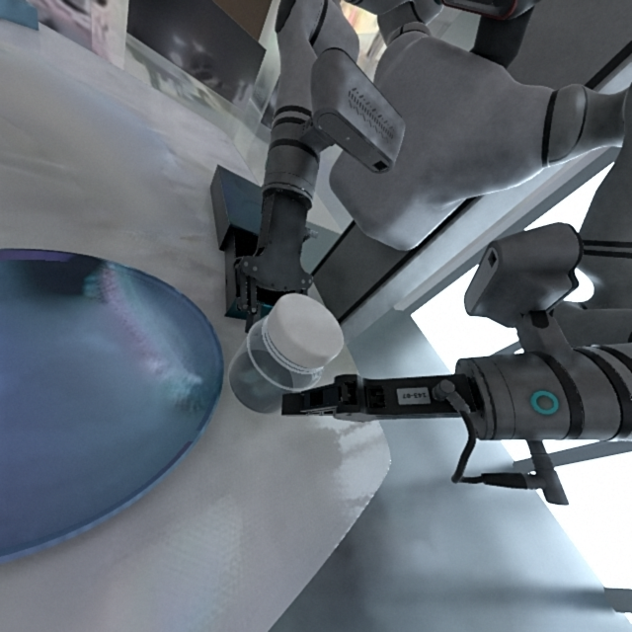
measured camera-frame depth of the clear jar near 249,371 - 0.202 meters
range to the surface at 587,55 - 0.354 meters
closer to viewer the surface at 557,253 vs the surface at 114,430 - the surface at 557,253
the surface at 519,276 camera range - 0.156 meters
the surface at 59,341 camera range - 0.219 meters
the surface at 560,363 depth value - 0.144 meters
